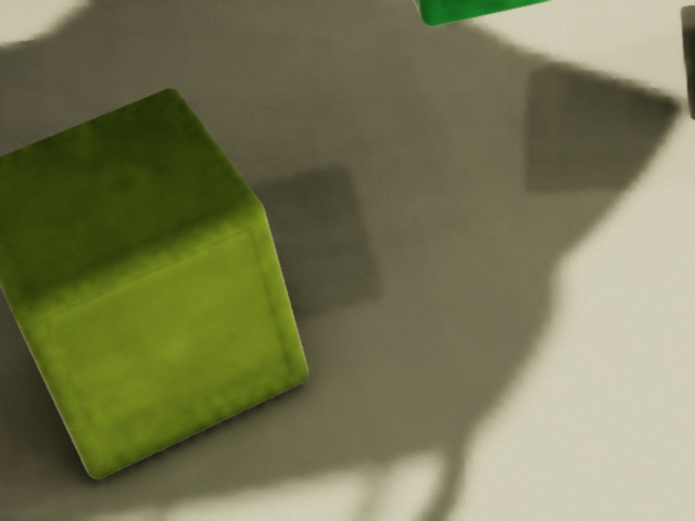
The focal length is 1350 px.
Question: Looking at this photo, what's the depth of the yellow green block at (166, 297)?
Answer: ~270 mm

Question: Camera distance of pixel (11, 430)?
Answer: ~307 mm

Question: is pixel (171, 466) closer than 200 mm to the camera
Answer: no

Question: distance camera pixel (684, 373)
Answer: ~286 mm

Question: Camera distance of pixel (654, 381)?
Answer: ~286 mm

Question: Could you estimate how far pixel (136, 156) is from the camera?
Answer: ~286 mm

